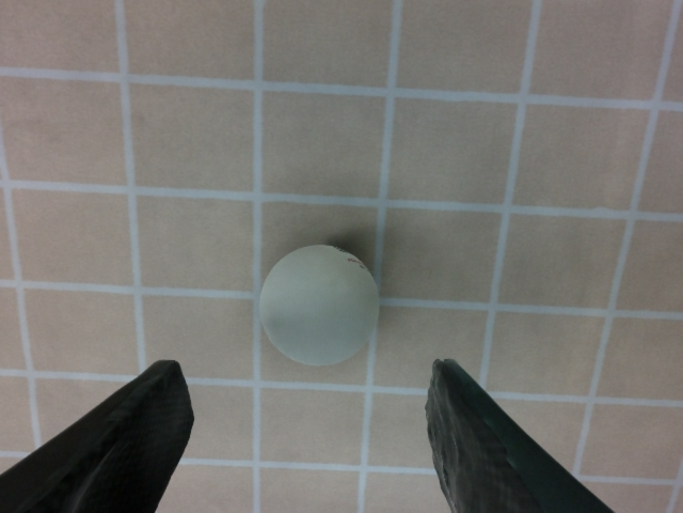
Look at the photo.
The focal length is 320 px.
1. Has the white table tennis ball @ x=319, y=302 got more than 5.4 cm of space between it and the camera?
yes
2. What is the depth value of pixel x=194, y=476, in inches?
about 5.8 in
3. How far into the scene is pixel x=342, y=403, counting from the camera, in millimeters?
about 141 mm
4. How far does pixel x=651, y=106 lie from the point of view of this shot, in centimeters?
about 11.8 cm
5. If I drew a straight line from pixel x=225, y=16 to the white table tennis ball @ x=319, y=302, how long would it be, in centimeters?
about 10.4 cm
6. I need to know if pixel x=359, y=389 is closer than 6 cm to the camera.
no
